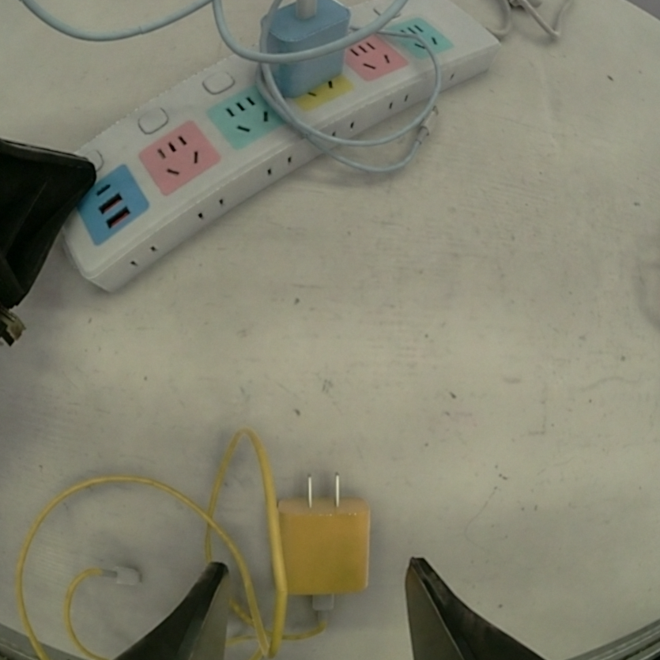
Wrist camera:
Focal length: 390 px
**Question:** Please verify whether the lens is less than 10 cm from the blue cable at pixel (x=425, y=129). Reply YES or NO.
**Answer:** NO

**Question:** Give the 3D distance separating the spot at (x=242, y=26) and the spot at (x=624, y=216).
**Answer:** Approximately 31.5 cm.

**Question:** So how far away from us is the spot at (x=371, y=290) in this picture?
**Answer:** It's roughly 20.3 cm from the lens.

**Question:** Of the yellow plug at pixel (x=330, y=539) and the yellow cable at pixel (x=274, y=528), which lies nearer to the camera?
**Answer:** Closer: the yellow cable

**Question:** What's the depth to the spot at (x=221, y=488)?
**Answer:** Estimated at 18.4 cm.

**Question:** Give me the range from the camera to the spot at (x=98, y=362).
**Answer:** Roughly 18.7 cm from the viewpoint.

